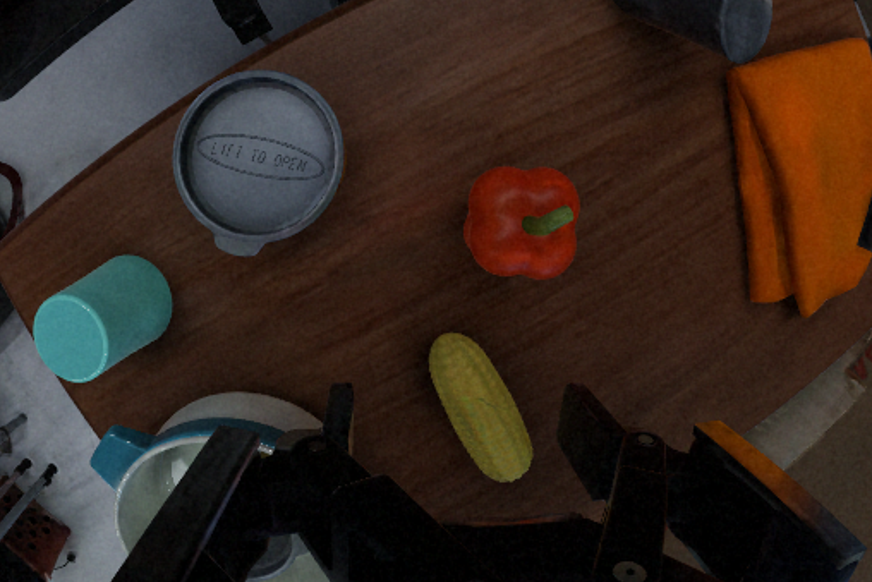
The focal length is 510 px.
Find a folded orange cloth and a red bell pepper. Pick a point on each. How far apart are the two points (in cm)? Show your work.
Folded orange cloth: at (797, 151), depth ~ 21.4 cm
Red bell pepper: at (541, 222), depth ~ 17.6 cm
Gap across the image ~ 19.4 cm
Depth gap = 21.4 - 17.6 = 3.8 cm
Total distance = sqrt(gap across the image**2 + depth gap**2) = sqrt(19.4**2 + 3.8**2) = 19.8 cm
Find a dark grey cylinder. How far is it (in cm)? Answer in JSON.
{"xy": [661, 0], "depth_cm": 18.0}
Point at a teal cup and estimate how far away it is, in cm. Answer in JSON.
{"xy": [110, 306], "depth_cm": 19.7}
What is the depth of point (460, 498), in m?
0.284
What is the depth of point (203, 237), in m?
0.245
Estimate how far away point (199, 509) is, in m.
0.086
